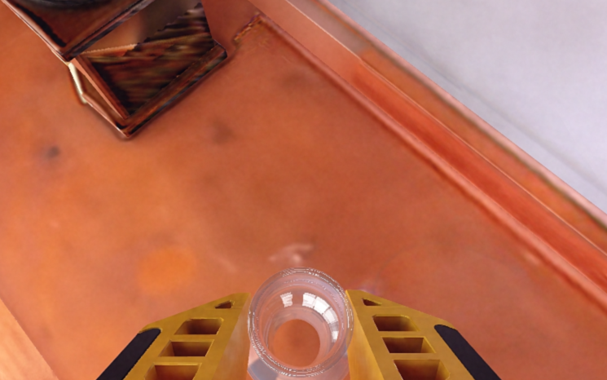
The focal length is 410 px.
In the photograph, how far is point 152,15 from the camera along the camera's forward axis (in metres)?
0.222

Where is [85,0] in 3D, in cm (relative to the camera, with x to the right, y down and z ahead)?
(-10.4, -9.1, 19.5)

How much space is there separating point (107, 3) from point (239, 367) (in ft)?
0.586

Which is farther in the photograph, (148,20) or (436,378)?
(148,20)

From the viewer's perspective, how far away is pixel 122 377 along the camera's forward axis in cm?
8.9

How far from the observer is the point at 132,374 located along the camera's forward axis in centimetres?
8.9

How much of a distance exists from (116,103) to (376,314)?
0.203 m

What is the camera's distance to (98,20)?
19.4 centimetres

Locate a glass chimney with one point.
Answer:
(266,318)

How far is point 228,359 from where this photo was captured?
104 millimetres

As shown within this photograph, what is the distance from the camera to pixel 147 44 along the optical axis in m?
0.232

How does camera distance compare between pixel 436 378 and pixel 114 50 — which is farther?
pixel 114 50

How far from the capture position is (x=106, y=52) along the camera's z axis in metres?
0.214

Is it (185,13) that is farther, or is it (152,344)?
(185,13)

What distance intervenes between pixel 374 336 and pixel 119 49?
7.82 inches

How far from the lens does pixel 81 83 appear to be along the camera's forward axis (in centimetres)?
26.8

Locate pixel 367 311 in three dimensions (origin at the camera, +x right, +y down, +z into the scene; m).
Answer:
(0.019, 0.036, 0.120)
